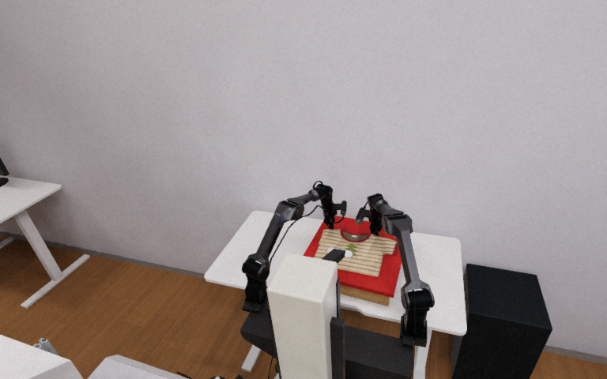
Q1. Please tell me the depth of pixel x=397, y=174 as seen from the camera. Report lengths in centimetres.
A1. About 178 centimetres.

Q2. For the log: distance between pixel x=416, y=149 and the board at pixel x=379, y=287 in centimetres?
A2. About 68 centimetres.

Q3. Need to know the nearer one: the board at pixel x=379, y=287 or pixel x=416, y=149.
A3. The board at pixel x=379, y=287.

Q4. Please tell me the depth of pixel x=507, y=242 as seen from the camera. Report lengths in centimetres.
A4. About 178 centimetres.

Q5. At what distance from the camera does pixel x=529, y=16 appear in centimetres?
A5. About 129 centimetres.

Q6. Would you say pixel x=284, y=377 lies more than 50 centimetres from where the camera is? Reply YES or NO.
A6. YES.

